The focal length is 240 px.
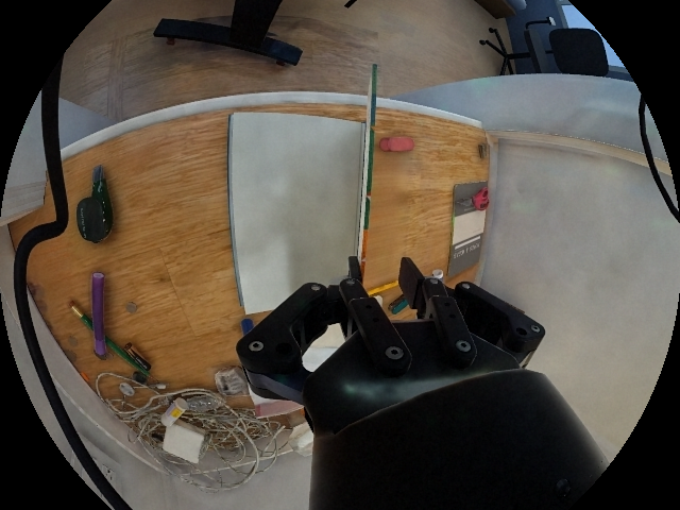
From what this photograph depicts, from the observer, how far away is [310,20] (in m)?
0.70

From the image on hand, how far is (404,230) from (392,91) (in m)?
1.07

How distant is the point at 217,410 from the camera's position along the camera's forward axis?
314mm

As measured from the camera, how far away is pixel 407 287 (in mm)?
150

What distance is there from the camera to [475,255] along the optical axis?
1.665ft

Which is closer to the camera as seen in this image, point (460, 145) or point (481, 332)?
point (481, 332)

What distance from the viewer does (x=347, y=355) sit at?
0.08 metres

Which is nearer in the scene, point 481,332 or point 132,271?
point 481,332

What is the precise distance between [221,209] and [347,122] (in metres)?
0.17

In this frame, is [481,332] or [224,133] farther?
[224,133]

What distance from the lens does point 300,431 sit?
0.33 meters

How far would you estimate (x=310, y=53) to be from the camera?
0.78 meters

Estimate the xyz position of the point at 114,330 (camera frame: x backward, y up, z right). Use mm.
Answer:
(-204, -104, -309)

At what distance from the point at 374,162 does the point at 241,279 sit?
0.23 meters

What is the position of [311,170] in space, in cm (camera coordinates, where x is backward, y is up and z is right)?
(-24.3, 9.1, -3.0)

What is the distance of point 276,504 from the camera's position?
0.26m

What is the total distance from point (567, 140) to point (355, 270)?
47.9 centimetres
